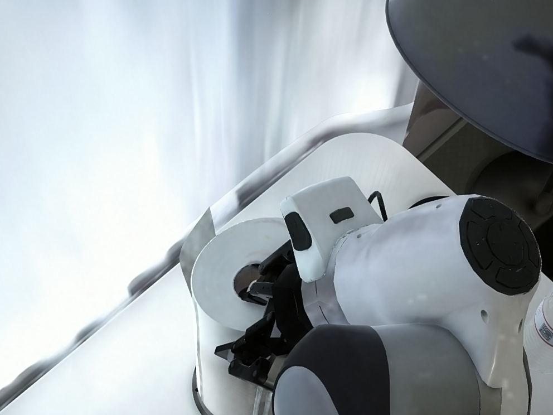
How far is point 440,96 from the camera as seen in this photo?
760 millimetres

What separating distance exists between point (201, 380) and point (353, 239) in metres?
0.425

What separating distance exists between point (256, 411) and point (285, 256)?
24.9 centimetres

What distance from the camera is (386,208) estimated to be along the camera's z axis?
135.0 cm

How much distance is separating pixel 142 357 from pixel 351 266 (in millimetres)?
536

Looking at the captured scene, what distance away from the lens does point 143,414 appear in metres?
1.232

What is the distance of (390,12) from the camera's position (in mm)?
802

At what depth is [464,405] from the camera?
700mm

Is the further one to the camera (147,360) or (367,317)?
(147,360)

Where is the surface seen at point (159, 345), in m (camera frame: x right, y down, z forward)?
(-0.135, 0.158, 1.267)

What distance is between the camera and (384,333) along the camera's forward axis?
2.313 ft

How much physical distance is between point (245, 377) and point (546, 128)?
0.324m

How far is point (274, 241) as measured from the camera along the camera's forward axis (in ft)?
3.321

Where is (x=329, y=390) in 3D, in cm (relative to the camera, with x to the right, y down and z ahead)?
(3.2, 11.0, 66.5)

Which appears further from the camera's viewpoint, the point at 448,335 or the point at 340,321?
the point at 340,321

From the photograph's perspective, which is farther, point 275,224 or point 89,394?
point 89,394

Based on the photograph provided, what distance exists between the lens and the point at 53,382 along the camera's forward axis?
49.03 inches

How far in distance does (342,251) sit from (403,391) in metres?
0.149

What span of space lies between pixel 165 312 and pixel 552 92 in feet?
2.166

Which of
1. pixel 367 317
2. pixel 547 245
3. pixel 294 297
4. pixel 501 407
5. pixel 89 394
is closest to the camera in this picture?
pixel 501 407

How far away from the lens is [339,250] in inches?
31.58

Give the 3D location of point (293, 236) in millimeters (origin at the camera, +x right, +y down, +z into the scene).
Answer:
(13, 22, 831)

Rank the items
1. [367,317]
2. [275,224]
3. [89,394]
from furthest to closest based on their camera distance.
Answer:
[89,394]
[275,224]
[367,317]
